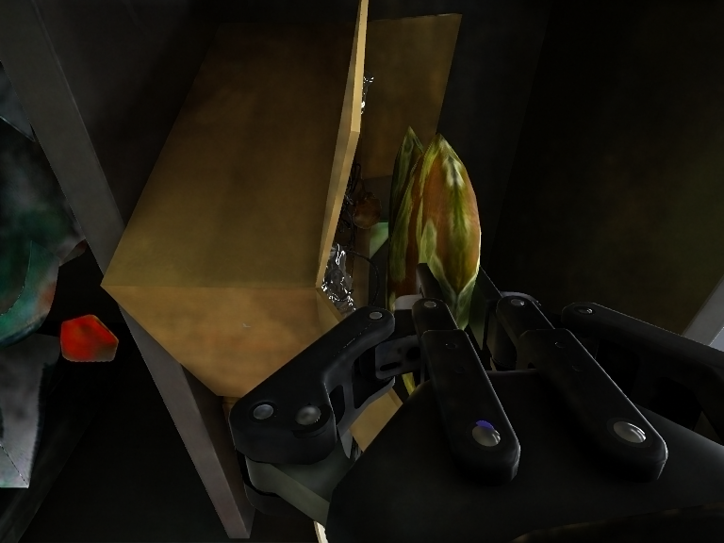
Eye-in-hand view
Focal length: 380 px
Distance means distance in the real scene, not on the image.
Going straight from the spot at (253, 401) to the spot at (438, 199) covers 98 millimetres.
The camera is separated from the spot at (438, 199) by 144 millimetres.
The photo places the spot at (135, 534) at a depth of 467 millimetres.
